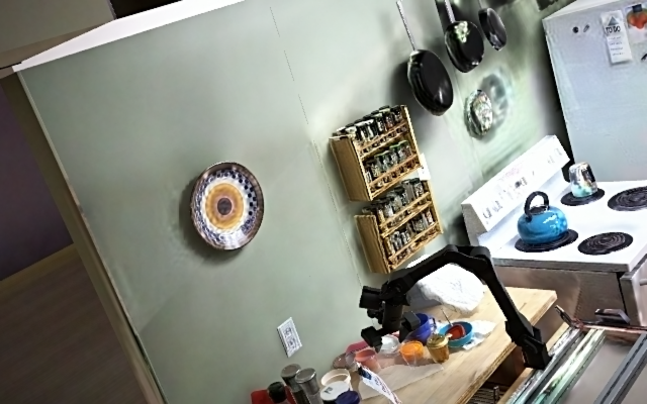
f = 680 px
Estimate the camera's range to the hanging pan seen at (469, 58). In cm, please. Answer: 267cm
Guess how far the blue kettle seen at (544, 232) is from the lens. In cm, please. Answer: 267cm
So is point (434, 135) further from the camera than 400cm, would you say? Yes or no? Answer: no
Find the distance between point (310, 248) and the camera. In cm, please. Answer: 230cm
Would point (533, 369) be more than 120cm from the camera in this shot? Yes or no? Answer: yes
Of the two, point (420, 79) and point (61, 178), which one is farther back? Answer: point (420, 79)
